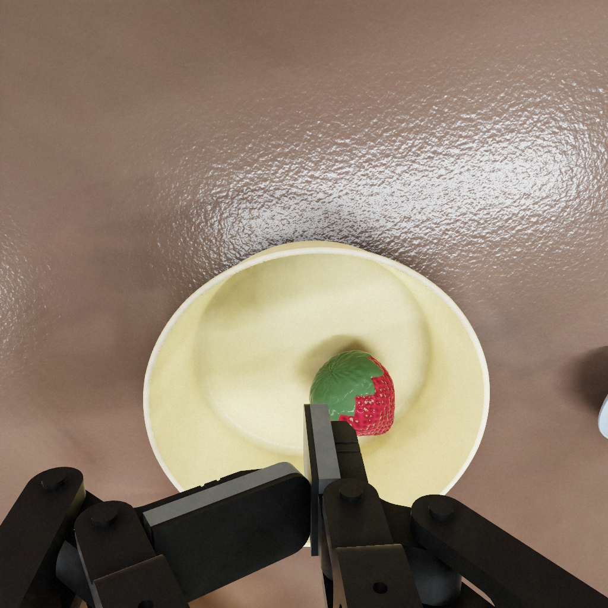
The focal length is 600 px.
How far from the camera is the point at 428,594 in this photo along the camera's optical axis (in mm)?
124

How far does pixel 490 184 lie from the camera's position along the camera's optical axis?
0.22 meters

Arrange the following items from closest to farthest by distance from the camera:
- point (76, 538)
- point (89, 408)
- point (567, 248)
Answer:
point (76, 538)
point (567, 248)
point (89, 408)

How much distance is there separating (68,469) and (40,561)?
1.12 inches

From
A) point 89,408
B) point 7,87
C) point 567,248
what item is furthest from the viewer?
point 89,408

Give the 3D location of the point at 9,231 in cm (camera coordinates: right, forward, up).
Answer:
(-11.1, 22.5, 2.7)

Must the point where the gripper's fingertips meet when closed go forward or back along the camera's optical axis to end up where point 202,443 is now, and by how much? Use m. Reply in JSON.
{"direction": "forward", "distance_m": 0.066}

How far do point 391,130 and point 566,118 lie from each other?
6.3 cm

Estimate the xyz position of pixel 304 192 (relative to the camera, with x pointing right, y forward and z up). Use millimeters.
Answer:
(0, 223, 41)

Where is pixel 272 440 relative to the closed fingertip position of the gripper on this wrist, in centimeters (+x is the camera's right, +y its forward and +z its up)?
(-1.5, 9.1, -2.0)

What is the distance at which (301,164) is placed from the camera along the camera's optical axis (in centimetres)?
21.9

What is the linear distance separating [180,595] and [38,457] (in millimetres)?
194

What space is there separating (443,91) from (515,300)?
88 millimetres

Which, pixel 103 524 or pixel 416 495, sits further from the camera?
pixel 416 495

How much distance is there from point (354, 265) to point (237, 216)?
0.05m

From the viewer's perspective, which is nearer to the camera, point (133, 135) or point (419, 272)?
point (133, 135)

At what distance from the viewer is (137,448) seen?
263 millimetres

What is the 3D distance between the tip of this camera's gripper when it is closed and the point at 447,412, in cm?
8.1

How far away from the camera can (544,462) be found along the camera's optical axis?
27.3 cm

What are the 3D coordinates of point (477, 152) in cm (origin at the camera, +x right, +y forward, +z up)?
(6.3, 21.9, 5.6)

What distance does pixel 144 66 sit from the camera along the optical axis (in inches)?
8.06

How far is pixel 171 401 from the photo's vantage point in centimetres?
21.9

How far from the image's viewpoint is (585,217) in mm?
230

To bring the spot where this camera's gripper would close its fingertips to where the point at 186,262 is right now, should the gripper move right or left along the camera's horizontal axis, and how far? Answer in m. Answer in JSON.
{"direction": "left", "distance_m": 0.047}

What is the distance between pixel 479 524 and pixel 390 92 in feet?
0.49

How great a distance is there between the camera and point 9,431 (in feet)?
0.85

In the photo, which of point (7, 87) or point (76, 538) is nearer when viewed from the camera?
point (76, 538)
